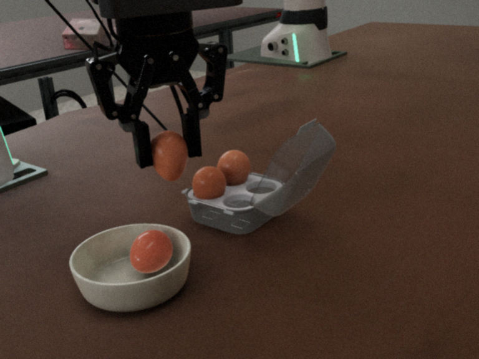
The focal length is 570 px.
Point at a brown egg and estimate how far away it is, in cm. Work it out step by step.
Location: (163, 147)
Opposite edges: (167, 130), (173, 180)
Size in pixels = sqrt((173 - 167)^2 + (180 - 130)^2) = 50 px
Physical size: about 5.3 cm
Distance = focal length * physical size / size in pixels = 570 * 5.3 / 50 = 60.4 cm
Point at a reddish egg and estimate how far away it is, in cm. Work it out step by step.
Location: (159, 252)
Opposite edges: (130, 251), (172, 251)
Size in pixels = 172 - 130 = 42 px
Physical size: about 4.4 cm
Distance = focal length * physical size / size in pixels = 570 * 4.4 / 42 = 59.7 cm
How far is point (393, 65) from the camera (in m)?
1.440
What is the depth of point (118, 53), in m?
0.537
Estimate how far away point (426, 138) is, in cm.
92.6
